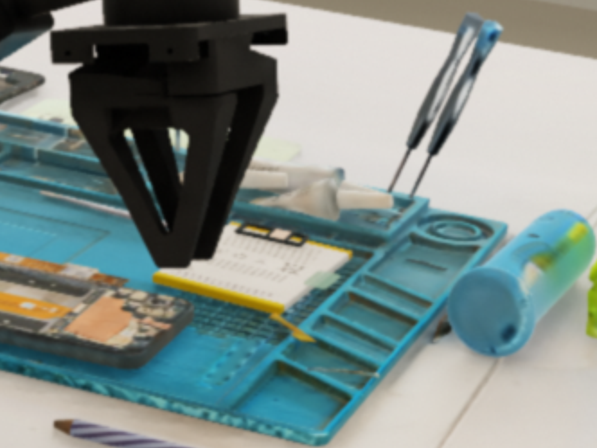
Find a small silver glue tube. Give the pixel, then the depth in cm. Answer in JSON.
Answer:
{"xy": [317, 198], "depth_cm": 113.4}

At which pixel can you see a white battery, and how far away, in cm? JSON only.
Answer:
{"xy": [277, 276], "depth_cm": 105.9}

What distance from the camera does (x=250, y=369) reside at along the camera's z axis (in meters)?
0.963

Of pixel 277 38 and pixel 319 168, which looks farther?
pixel 319 168

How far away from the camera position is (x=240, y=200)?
1161 millimetres

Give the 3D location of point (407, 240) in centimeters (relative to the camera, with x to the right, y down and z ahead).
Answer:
(5.6, 0.8, 113.4)

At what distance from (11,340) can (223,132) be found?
0.145m

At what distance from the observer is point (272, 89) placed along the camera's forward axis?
931 mm

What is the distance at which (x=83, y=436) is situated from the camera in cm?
88.6

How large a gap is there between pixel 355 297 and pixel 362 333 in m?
0.046

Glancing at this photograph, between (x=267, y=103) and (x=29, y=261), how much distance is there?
0.184 metres

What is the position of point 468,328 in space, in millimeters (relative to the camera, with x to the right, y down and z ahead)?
(77, 47, 1005)

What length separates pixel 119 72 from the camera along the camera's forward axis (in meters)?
0.913

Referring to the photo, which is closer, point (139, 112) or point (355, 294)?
point (139, 112)

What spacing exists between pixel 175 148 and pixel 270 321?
220 mm

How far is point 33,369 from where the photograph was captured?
0.935 meters

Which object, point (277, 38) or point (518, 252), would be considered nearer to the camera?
point (277, 38)

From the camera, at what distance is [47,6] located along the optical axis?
36.75 inches

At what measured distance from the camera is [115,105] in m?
0.895
